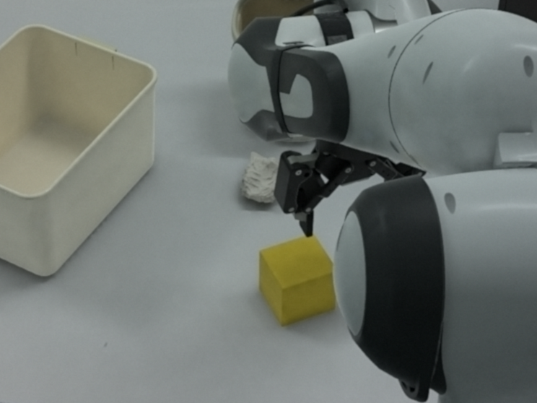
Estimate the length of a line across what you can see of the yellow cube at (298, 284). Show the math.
True size ≈ 8.3 cm
Opposite edges: (284, 242), (309, 317)
Size in pixels = √((309 − 284)² + (317 − 242)²) = 79 px
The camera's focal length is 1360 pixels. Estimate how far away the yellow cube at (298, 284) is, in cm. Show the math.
Depth = focal length × true size ÷ size in pixels = 1360 × 8.3 ÷ 79 = 142.9 cm
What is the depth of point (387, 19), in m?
1.071
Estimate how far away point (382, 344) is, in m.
0.711
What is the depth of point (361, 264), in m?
0.706
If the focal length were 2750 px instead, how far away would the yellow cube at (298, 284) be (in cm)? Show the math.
Depth = focal length × true size ÷ size in pixels = 2750 × 8.3 ÷ 79 = 288.9 cm
